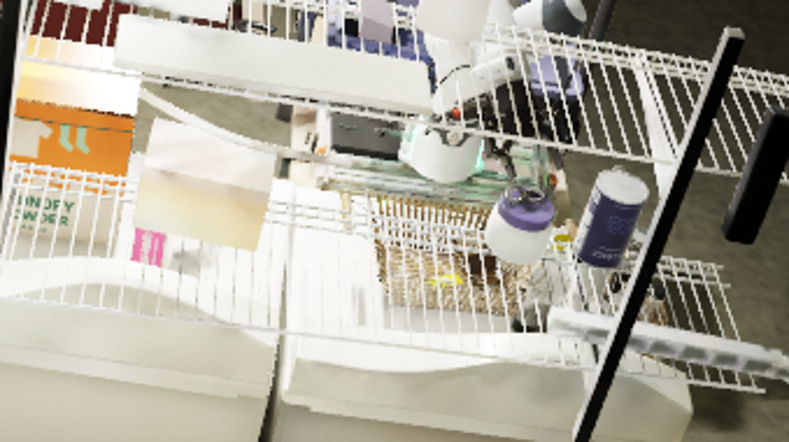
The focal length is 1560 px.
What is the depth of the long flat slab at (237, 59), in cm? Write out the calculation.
True size ≈ 39.7 cm
Opposite edges: (116, 40), (430, 90)
Size in pixels = √((430 - 116)² + (90 - 40)²) = 318 px
Depth = focal length · true size / size in pixels = 1560 · 39.7 / 318 = 194.8 cm
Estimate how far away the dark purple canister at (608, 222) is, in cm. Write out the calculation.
True size ≈ 16.2 cm
Opposite edges: (592, 267), (628, 172)
Size in pixels = √((628 - 592)² + (267 - 172)²) = 102 px
Depth = focal length · true size / size in pixels = 1560 · 16.2 / 102 = 247.8 cm
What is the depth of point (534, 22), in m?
2.710
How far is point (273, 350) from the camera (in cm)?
246.6
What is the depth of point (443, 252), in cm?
292.7
